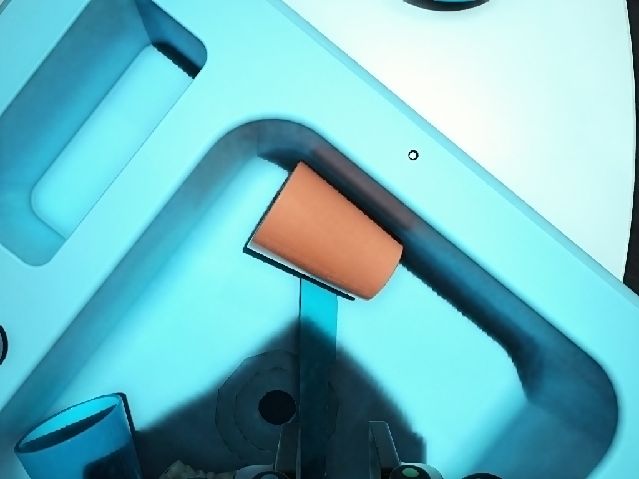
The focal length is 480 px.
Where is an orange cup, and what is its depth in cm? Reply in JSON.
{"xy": [325, 225], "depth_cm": 17.8}
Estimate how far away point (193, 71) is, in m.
0.19
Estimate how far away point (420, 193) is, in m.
0.15
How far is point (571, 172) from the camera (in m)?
0.26
